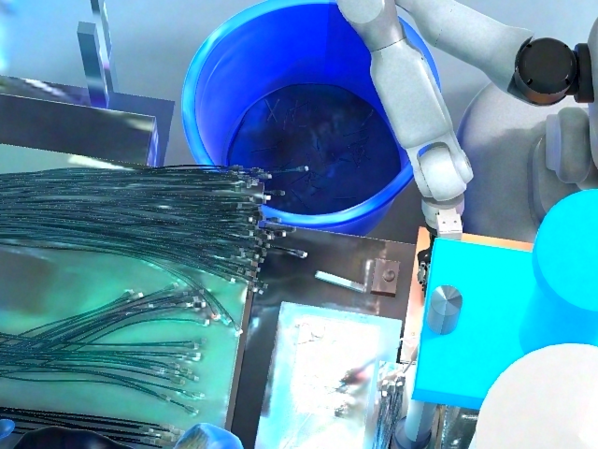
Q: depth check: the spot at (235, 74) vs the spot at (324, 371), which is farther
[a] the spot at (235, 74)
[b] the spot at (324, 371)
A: [a] the spot at (235, 74)
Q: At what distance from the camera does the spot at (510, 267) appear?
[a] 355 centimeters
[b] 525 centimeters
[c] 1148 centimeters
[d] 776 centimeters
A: [a] 355 centimeters
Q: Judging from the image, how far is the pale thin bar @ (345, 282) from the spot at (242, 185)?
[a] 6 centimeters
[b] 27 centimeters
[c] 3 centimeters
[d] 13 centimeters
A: [b] 27 centimeters
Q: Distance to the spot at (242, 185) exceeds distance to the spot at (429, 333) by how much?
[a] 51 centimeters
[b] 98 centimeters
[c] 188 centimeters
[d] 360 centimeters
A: [b] 98 centimeters
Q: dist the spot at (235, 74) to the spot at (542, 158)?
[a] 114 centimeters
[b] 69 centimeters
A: [b] 69 centimeters
